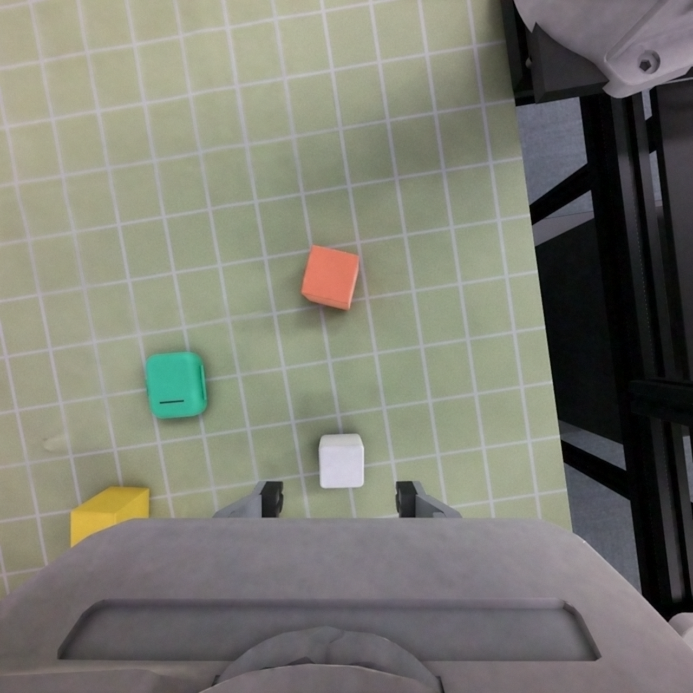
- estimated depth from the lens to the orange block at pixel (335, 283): 190 mm
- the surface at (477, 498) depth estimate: 229 mm
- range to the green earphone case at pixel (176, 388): 208 mm
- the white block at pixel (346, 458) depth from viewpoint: 197 mm
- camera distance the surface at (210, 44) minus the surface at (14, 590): 138 mm
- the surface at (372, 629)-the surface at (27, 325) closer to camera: The surface at (372, 629)
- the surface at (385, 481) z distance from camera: 229 mm
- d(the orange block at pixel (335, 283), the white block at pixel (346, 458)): 128 mm
